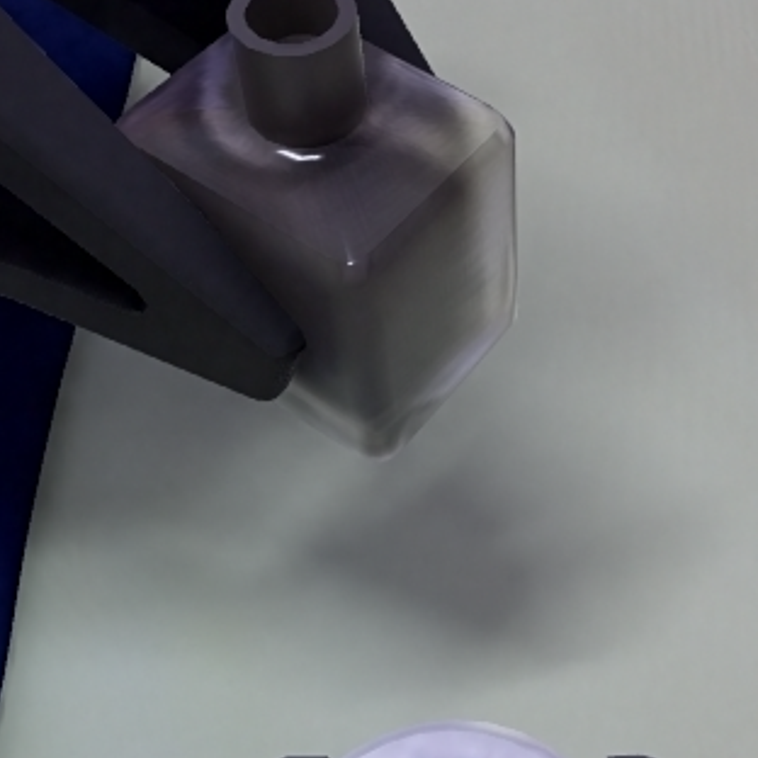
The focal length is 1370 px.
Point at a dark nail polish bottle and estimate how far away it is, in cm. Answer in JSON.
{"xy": [314, 159], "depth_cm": 12.5}
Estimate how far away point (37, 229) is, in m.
0.141
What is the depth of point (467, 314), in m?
0.141
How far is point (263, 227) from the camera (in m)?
0.122
